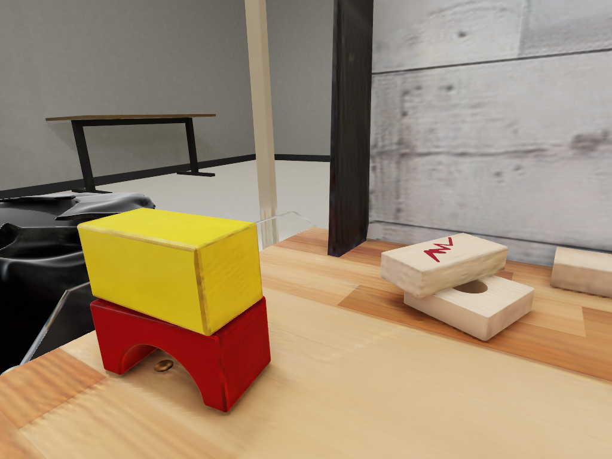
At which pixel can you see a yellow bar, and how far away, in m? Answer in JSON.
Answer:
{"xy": [204, 293], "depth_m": 0.105}

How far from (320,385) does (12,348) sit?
0.253 m

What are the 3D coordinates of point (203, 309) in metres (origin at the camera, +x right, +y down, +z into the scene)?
(-0.030, 0.024, 0.107)

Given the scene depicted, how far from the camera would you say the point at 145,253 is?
0.370 ft

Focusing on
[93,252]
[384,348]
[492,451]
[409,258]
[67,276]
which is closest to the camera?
[492,451]

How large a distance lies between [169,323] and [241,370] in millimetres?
29

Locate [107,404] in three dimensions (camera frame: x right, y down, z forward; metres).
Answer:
(-0.069, 0.061, 0.126)

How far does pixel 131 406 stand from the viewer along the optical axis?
12.5 cm

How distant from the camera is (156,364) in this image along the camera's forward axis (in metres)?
0.146

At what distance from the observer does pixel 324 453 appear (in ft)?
0.343

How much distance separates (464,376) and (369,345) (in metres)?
0.038

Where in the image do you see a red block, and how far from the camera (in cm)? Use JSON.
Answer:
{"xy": [124, 330], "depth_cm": 12.9}

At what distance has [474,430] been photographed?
0.363 ft

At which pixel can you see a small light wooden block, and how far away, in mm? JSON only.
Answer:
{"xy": [588, 272], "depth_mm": 187}

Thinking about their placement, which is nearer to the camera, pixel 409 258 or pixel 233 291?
pixel 233 291

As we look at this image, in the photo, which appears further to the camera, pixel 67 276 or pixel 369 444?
pixel 67 276

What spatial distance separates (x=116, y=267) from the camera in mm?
123

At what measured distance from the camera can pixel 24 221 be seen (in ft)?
1.305

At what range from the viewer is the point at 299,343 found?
157 millimetres
